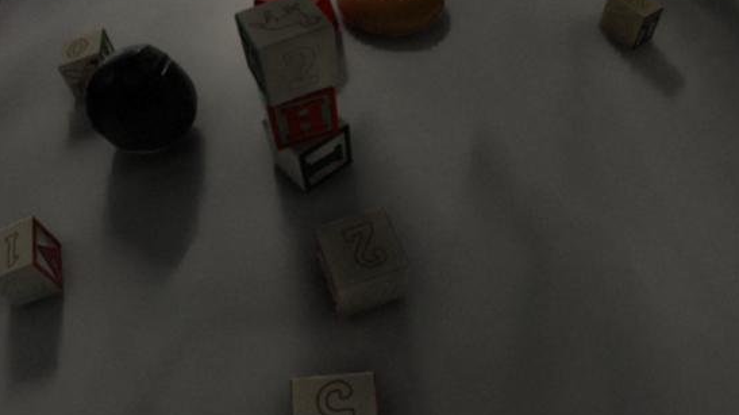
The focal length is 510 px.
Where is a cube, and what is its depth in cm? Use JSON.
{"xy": [349, 253], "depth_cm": 20.0}
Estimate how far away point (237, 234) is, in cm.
24.7
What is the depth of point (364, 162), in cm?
25.7
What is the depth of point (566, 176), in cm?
23.9
